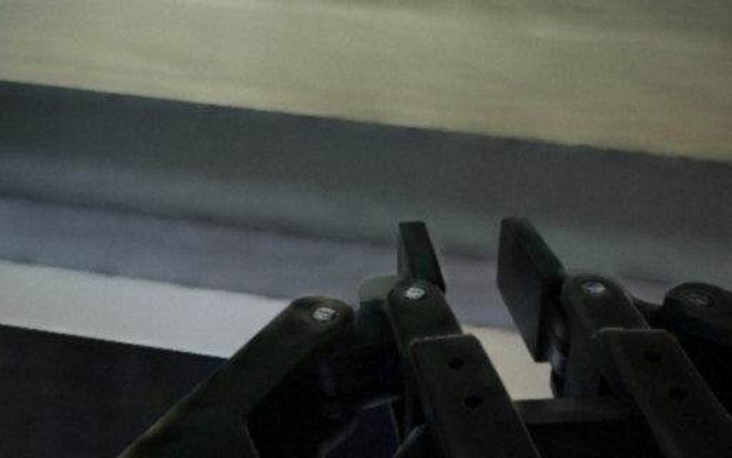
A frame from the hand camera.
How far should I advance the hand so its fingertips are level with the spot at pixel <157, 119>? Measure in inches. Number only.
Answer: 6.3
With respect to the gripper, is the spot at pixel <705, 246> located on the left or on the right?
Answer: right
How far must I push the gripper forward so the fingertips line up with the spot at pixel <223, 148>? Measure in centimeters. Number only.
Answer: 15.0
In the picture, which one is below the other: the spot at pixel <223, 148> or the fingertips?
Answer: the fingertips
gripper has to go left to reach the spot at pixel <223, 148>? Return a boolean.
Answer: true
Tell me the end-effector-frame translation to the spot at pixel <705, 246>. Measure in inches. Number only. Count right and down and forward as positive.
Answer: (5.4, 2.0, 3.9)
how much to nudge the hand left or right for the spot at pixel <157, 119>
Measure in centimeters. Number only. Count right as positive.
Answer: -12.2
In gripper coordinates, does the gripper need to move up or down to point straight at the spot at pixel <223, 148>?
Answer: down
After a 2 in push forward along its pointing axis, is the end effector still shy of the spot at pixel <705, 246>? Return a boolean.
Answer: true
